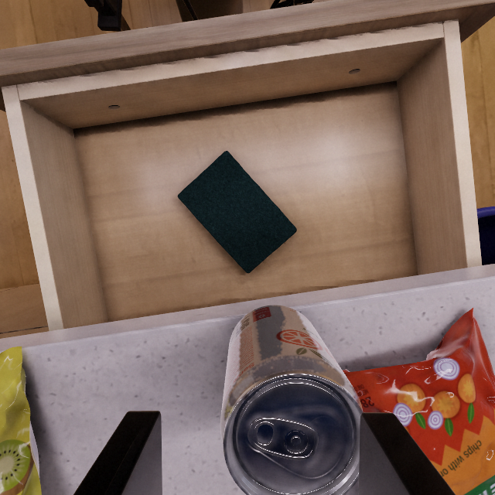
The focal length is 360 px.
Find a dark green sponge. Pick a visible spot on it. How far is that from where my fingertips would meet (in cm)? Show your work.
Where the fingertips would meet: at (259, 448), depth ≈ 8.0 cm
Dark green sponge: at (220, 186), depth ≈ 36.1 cm
Ahead = object depth − fingertip depth = 36.1 − 8.0 = 28.1 cm
Right of the fingertips ≈ -3.0 cm
Down from the fingertips ≈ -10.6 cm
Total distance = √(ahead² + right² + down²) = √(28.1² + (-3.0)² + (-10.6)²) = 30.2 cm
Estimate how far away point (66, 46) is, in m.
0.264
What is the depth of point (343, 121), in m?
0.374
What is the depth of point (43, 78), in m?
0.279
